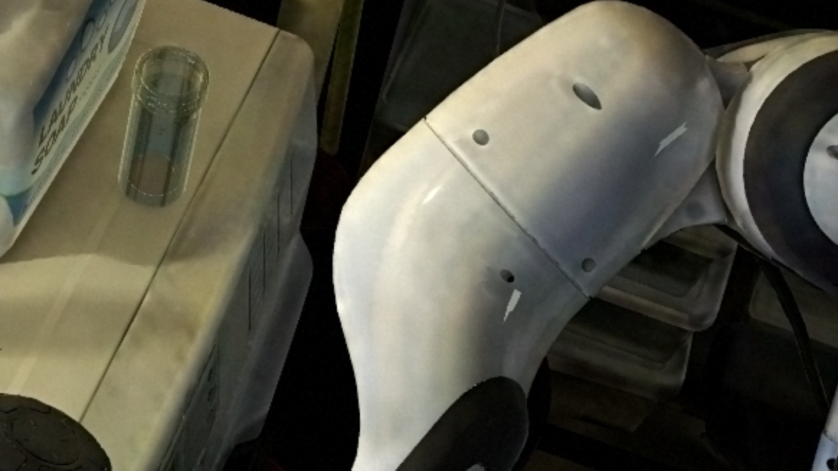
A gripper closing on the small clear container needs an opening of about 4cm.
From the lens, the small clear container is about 182cm away.
